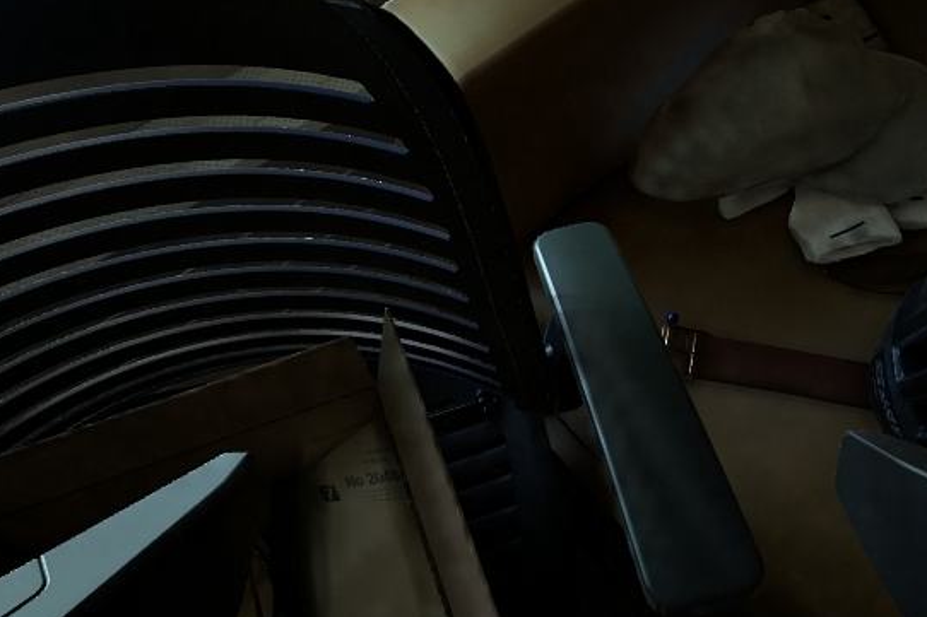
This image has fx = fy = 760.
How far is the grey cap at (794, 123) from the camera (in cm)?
65.7
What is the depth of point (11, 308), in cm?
44.3
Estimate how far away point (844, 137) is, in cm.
66.0
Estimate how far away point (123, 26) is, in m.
0.335
